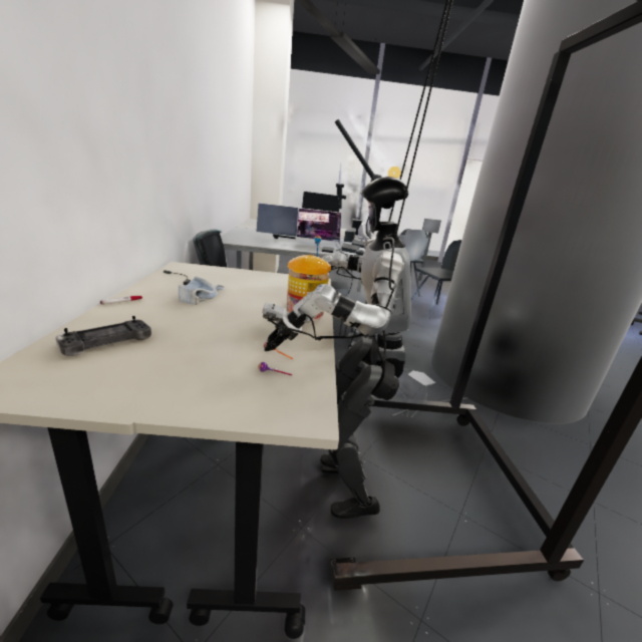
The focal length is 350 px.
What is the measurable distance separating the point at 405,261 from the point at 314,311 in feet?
1.094

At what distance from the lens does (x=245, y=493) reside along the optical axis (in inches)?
33.17

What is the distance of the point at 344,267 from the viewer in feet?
4.731

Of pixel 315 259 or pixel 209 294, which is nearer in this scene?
pixel 315 259

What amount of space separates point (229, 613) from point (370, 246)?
1238 millimetres

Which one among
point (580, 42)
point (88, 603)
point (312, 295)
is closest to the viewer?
point (312, 295)

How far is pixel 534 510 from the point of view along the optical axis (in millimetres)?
1420

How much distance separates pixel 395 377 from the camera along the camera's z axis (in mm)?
1163

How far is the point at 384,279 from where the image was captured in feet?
3.030

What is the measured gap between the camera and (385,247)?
1.037 m

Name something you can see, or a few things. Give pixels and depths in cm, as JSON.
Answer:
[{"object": "dark gray game controller", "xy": [82, 337], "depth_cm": 92.5}, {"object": "light blue cloth", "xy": [197, 286], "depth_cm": 139.0}]

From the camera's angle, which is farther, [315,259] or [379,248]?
[315,259]

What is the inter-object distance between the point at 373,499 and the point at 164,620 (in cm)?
80.2

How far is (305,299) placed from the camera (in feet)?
2.957

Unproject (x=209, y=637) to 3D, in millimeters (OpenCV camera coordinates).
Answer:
(-331, 937, 1023)

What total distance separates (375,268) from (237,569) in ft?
3.007

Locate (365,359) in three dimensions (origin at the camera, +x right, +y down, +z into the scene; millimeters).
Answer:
(173, 150, 1342)

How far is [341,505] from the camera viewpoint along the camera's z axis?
141.4cm
